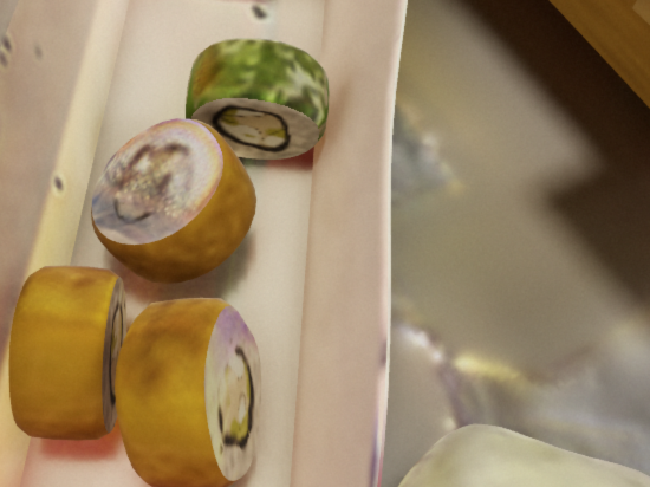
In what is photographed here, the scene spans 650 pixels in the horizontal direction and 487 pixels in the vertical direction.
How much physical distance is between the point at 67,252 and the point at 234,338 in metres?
0.076

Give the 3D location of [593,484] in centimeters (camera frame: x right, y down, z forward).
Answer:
(5.5, 5.0, 16.3)

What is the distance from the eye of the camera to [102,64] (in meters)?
0.260

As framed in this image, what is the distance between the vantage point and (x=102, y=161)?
250 millimetres

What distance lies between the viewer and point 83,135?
245mm

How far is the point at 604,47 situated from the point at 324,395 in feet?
0.479

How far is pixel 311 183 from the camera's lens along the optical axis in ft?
0.828

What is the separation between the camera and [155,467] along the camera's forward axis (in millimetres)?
169

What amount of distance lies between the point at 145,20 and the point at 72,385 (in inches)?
6.13

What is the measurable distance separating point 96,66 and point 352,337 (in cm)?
13.6

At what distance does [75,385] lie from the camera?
0.172m

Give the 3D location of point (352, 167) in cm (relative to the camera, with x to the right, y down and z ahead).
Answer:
(0.7, -2.0, 20.9)

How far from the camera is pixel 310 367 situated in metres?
0.212

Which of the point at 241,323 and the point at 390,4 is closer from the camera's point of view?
the point at 241,323

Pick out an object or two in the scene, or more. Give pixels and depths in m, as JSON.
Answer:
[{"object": "golden sushi slice", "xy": [203, 424], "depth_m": 0.164}, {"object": "green sushi roll slice", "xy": [273, 99], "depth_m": 0.220}]

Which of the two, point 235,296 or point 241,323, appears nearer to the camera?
point 241,323

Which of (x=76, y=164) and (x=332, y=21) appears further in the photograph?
(x=332, y=21)

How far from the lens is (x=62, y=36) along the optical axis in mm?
237
